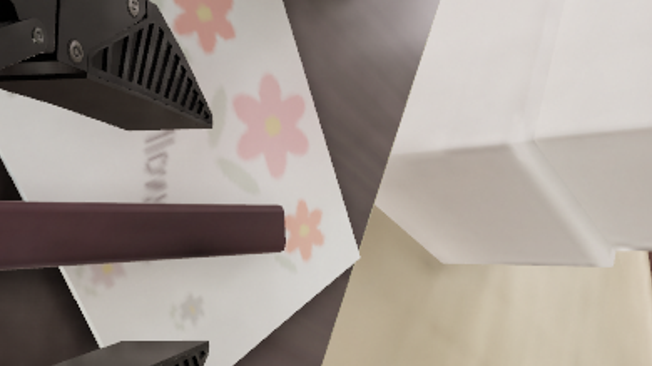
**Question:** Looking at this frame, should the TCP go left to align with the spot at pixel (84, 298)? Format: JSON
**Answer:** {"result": true}

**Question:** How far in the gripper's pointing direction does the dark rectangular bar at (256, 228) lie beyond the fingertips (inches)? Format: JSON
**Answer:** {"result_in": 2.5}

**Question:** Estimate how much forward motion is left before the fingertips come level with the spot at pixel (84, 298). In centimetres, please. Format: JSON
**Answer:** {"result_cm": 1.8}

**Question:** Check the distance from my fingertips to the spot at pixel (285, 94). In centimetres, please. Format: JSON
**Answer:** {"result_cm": 11.7}

